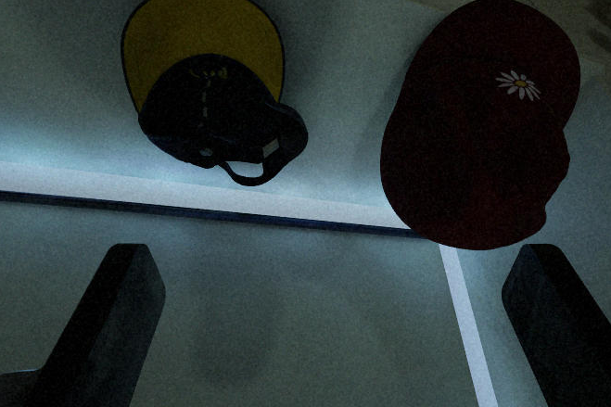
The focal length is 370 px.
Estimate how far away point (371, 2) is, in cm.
39.8
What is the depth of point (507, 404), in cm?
52.3
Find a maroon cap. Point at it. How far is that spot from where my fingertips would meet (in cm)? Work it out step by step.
Where the fingertips would meet: at (332, 230), depth ~ 10.1 cm
Maroon cap: at (428, 136), depth ~ 36.9 cm
Ahead = object depth - fingertip depth = 36.9 - 10.1 = 26.8 cm
Right of the fingertips ~ 10.6 cm
Down from the fingertips ~ -4.4 cm
Total distance = sqrt(ahead**2 + right**2 + down**2) = sqrt(26.8**2 + 10.6**2 + (-4.4)**2) = 29.2 cm
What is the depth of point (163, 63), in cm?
40.0
